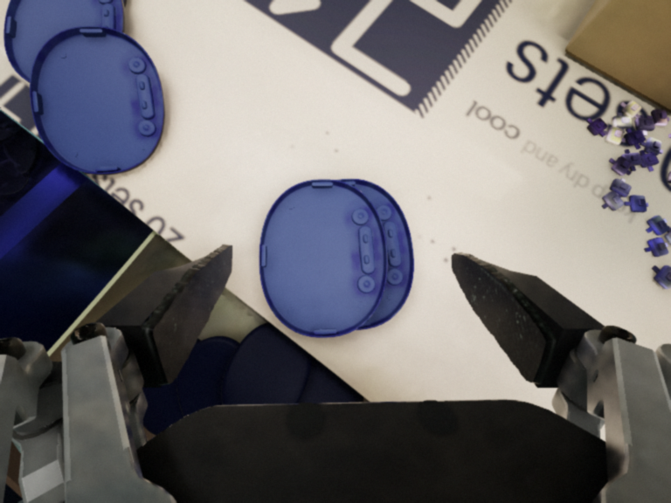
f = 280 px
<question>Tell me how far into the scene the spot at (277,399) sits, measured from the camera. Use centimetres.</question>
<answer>About 21.8 cm</answer>
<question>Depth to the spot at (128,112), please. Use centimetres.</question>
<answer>About 15.9 cm</answer>
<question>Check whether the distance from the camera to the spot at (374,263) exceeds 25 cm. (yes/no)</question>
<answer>No</answer>
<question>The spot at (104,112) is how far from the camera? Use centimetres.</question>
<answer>About 15.8 cm</answer>
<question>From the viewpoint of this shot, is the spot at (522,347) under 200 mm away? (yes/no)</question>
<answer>Yes</answer>
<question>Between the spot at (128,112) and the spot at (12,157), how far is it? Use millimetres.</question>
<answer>About 578 mm</answer>
